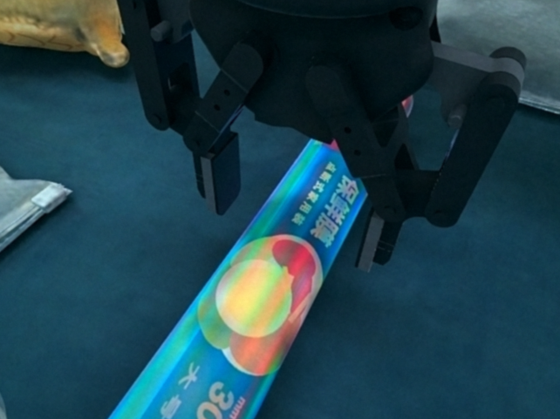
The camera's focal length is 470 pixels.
The distance between the lens and pixel <425, 387> is 0.21m.
Between pixel <518, 290> and pixel <406, 383>, the one that comes first in depth is pixel <406, 383>.
The camera's distance to pixel <222, 248> comes out to 0.26m.
The estimated depth of pixel <368, 91> from the camera is 0.15m.
The estimated depth of pixel <289, 368> from the camera is 0.21m.
